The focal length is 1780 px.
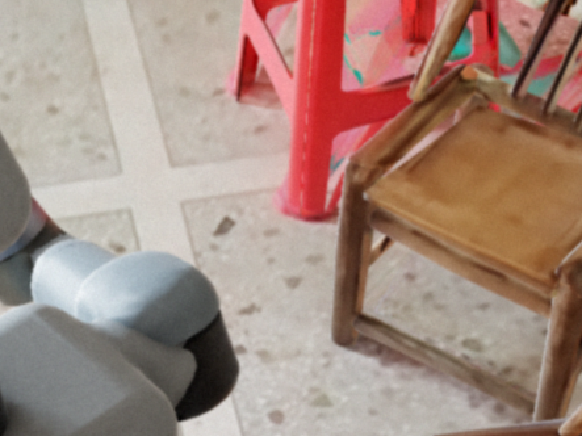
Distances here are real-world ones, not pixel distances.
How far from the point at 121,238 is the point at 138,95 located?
0.34 meters

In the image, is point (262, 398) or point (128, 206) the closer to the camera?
point (262, 398)

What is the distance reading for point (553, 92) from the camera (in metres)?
2.38

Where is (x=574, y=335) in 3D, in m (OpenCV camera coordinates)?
(0.352, 0.146, 2.210)

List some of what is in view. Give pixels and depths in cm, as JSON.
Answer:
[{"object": "wooden chair", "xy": [536, 219], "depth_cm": 225.2}]

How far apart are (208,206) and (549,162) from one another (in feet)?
1.97

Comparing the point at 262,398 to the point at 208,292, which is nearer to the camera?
the point at 208,292

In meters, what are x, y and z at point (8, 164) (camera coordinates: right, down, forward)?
(-0.192, -0.036, 1.206)

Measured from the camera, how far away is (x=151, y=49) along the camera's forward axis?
9.819 ft

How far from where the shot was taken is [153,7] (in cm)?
307.9

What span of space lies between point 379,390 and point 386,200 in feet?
1.01

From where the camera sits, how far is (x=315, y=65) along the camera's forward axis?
2.53m

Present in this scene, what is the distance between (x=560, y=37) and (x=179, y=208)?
76.2 cm

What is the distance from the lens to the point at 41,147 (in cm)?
280.6

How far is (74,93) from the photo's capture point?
2905 mm

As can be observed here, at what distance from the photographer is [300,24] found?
8.266ft

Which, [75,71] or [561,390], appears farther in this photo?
[75,71]

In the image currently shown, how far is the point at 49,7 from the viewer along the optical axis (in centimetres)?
307.7
